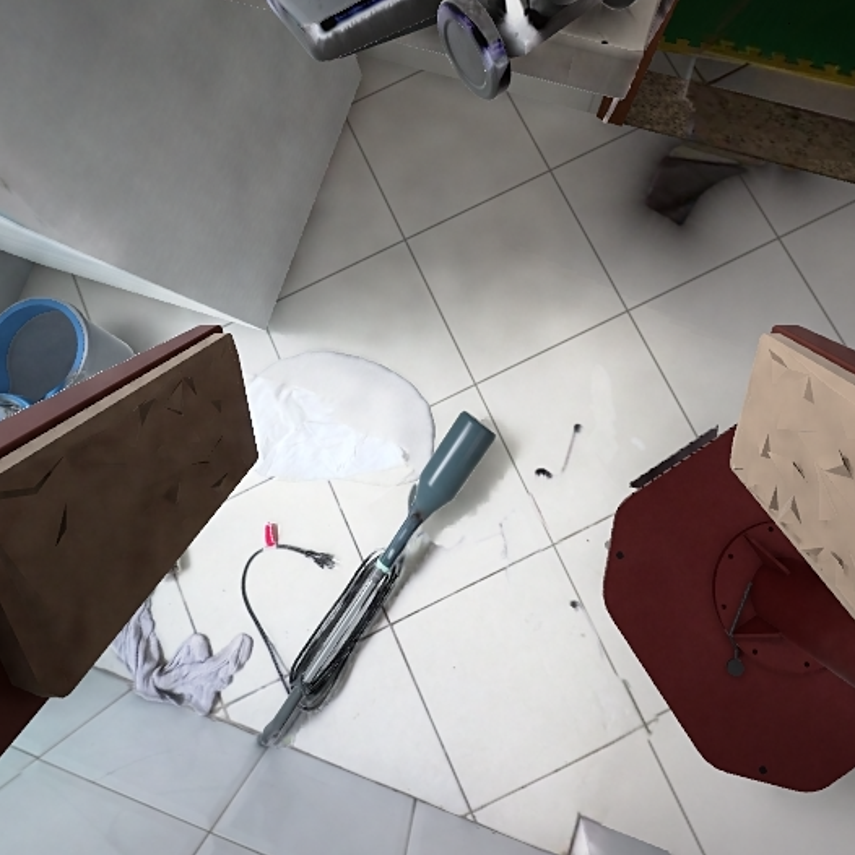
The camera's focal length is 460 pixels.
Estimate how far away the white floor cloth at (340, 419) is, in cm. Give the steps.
Real size ≈ 30.7 cm
Opposite edges: (338, 479), (344, 352)
Size in the image = sqrt((344 - 338)^2 + (479 - 352)^2) = 127 px
Distance from the camera = focal length * real size / size in the image = 460 * 30.7 / 127 = 111.2 cm
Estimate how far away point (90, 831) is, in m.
0.748
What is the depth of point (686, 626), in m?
0.821
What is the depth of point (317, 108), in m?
1.068
